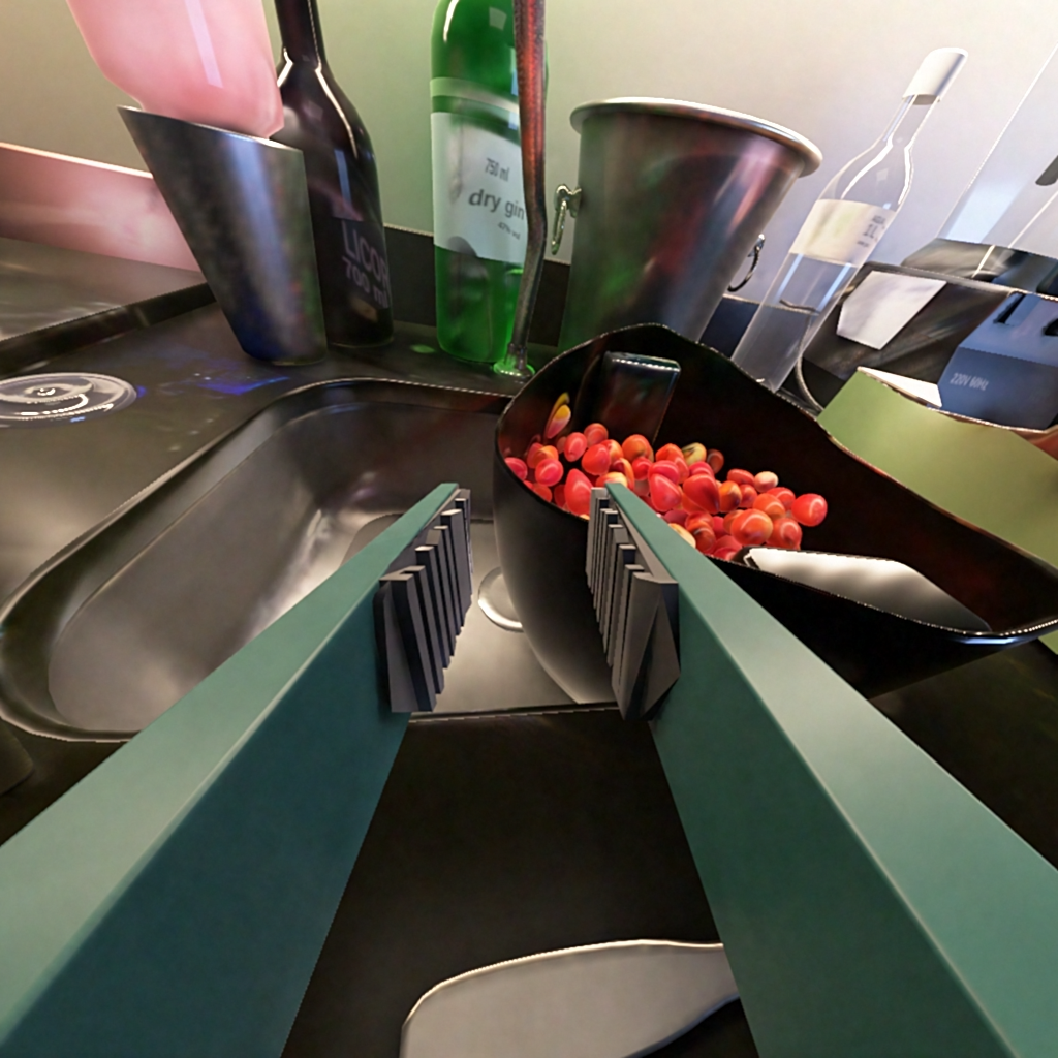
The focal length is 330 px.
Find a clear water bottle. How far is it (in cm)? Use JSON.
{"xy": [774, 334], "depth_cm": 44.5}
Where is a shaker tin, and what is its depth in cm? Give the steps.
Position in the image: (254, 232)
Opposite edges: (189, 247), (306, 185)
Size in the image = sqrt((306 - 189)^2 + (247 - 185)^2) = 132 px
Physical size: about 9.9 cm
Depth = focal length * physical size / size in the image = 330 * 9.9 / 132 = 24.8 cm
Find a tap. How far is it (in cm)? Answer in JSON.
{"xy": [509, 368], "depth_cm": 37.9}
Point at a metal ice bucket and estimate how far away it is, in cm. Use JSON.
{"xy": [650, 217], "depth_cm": 27.8}
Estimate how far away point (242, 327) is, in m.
0.281
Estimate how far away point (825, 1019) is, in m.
0.018
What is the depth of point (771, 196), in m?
0.274
